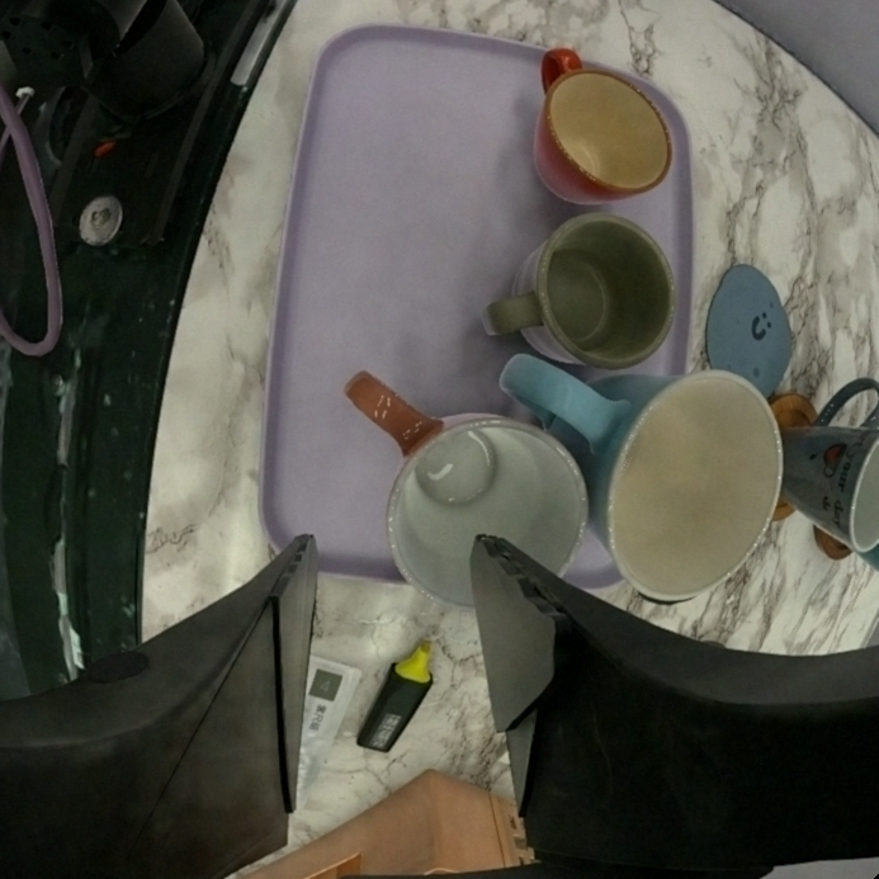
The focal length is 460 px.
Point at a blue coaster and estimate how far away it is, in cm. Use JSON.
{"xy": [733, 329], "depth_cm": 22.1}
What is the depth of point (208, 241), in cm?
21.6
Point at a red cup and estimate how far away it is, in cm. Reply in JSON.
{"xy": [577, 132], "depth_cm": 19.6}
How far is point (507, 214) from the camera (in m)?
0.21
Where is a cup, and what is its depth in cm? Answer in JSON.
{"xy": [527, 496], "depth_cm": 18.8}
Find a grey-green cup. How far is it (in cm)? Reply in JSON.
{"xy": [604, 294], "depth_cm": 21.3}
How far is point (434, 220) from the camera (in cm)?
21.4
